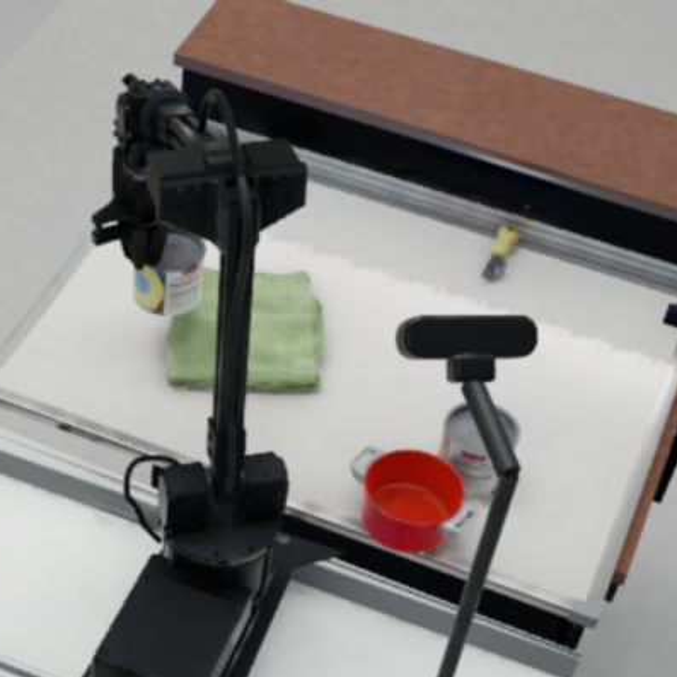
Input: Is the red pot located at (425, 515) more than 0.2 m in width? True or false?
Output: false
Input: Work out how far the red pot located at (425, 515) is from the camera's viewpoint.
Output: roughly 1.46 m
